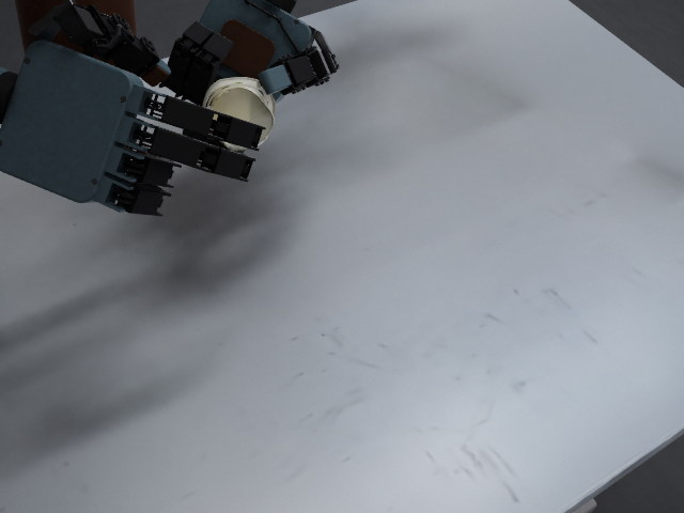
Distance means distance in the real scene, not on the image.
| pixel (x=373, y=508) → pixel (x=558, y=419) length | 21.2 cm |
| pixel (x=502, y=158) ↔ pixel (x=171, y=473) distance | 57.6 cm |
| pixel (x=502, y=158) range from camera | 112.3 cm |
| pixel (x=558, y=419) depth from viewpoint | 88.1 cm |
